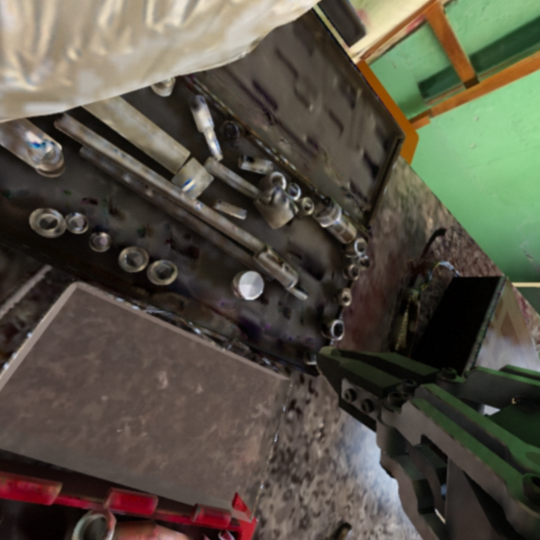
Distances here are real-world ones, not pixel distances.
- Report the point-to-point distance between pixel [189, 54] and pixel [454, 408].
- 15.5 centimetres
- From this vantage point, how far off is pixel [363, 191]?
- 26.8 centimetres
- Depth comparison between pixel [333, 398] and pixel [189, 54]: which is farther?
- pixel [333, 398]
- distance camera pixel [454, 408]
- 8.3 centimetres
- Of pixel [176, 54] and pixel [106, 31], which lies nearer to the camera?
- pixel [106, 31]
